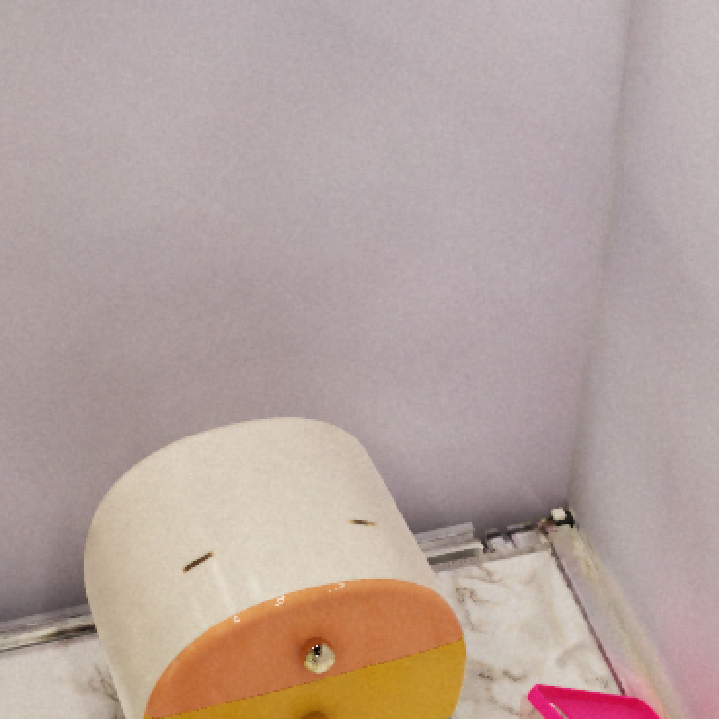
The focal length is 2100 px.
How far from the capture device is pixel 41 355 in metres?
1.544

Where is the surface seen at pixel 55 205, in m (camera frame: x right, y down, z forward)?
(-0.211, -0.107, 1.467)

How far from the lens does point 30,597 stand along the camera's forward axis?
1.693 meters

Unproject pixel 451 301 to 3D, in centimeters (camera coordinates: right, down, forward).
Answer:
(7.1, -4.5, 161.9)

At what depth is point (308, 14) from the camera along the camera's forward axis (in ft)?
4.684

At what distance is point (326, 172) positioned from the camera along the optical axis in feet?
4.961

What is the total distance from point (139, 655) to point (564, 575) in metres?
0.476

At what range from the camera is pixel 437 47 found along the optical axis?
57.99 inches

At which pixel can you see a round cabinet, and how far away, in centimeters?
(269, 718), 140.0 centimeters

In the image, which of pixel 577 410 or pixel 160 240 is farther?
pixel 577 410

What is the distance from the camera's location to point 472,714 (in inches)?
62.92

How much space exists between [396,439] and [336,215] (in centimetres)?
23.4

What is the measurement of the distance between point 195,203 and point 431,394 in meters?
0.283

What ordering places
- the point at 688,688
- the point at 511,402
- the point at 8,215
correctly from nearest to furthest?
the point at 8,215, the point at 688,688, the point at 511,402

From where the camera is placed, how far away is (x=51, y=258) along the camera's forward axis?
1493mm

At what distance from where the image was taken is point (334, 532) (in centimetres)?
138.9

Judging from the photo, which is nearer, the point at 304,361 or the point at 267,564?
the point at 267,564

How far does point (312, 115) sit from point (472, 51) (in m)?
0.122
